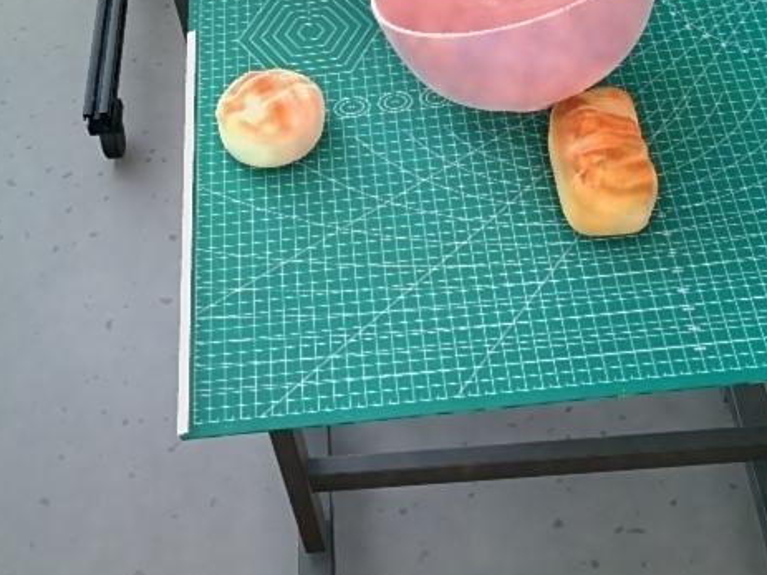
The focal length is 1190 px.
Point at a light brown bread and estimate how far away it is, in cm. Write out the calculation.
Location: (252, 123)
Edge pixels: (217, 118), (324, 118)
Size in pixels = 324 - 217 = 107 px
Real size ≈ 7.8 cm
Depth = focal length · real size / size in pixels = 1190 · 7.8 / 107 = 86.7 cm
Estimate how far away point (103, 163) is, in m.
1.912
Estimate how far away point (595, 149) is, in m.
0.785
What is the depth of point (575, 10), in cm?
73.9
